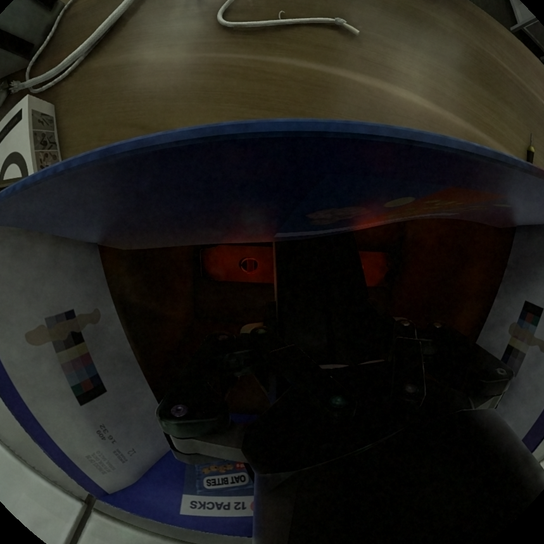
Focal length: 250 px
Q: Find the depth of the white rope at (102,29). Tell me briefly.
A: 154mm from the camera.
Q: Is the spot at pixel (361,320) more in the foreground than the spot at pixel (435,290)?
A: Yes
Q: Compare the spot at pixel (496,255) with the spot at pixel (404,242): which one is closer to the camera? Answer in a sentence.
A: That's the spot at pixel (496,255).
